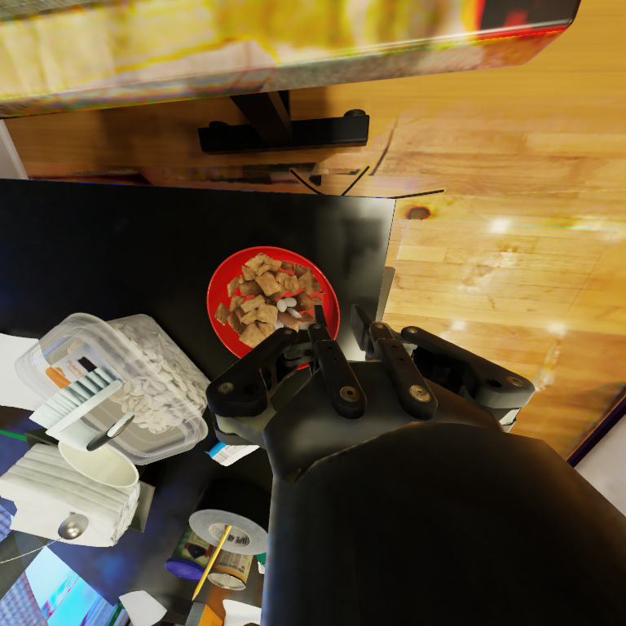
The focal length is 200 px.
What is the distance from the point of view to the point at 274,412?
0.08 m

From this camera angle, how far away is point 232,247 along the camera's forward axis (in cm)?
20.3

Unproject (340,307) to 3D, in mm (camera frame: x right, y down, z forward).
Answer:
(29, -6, 215)

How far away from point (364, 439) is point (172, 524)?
0.74 metres

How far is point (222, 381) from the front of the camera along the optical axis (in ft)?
0.27

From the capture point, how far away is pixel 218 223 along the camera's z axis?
196mm

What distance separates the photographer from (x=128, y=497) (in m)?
0.33

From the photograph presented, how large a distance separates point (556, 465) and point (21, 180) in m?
0.41

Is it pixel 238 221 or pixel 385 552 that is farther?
pixel 238 221

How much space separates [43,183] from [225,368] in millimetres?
263

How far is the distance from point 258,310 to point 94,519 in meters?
0.47

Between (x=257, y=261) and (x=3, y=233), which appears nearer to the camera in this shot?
(x=257, y=261)

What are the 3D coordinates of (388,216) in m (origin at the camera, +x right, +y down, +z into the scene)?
(0.066, -0.084, 0.176)

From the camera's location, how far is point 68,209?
20.8cm

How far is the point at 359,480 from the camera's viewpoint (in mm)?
34

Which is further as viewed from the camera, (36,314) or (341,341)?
(36,314)

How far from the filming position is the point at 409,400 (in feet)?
0.23
